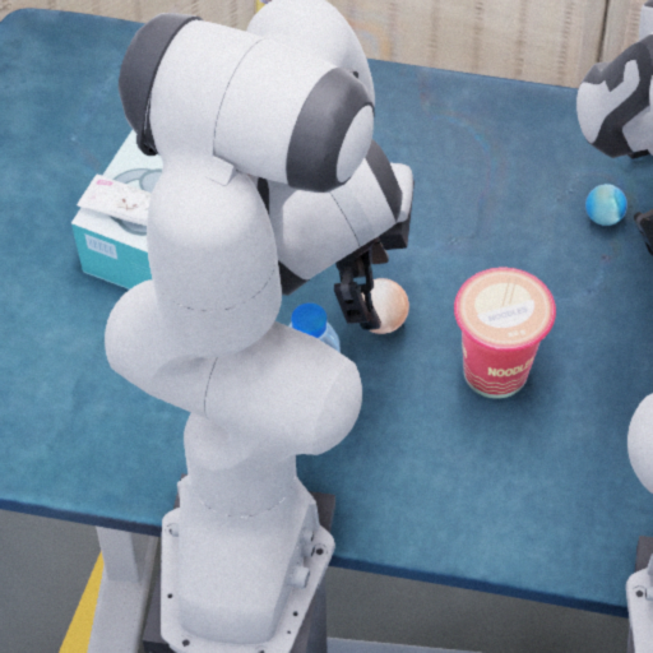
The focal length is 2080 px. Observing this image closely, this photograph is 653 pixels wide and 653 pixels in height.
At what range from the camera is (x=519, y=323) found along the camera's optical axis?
7.417ft

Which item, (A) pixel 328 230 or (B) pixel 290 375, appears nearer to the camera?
(B) pixel 290 375

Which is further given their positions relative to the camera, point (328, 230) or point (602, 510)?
point (602, 510)

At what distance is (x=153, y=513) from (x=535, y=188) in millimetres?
629

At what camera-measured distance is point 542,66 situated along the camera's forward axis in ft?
9.901

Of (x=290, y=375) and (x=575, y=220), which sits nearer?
(x=290, y=375)

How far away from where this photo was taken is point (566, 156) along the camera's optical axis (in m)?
2.553

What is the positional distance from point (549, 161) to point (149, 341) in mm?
812

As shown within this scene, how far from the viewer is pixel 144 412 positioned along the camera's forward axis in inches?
92.63

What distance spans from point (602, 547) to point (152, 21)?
847mm

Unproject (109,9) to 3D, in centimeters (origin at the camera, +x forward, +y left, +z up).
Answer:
(291.8, 30.5, 44.4)

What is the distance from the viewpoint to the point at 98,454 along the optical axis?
7.619 ft

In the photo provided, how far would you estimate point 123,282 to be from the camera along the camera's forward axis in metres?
2.441

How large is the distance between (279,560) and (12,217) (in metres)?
0.627

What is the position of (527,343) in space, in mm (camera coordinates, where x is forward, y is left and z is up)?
(2246, -217, -19)

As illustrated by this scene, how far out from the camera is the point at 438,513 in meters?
2.276

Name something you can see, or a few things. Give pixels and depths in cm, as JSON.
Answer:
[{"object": "red instant noodle cup", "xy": [515, 310], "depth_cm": 227.0}, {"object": "white tube", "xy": [125, 205], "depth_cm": 237.7}]

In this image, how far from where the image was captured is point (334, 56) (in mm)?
1765
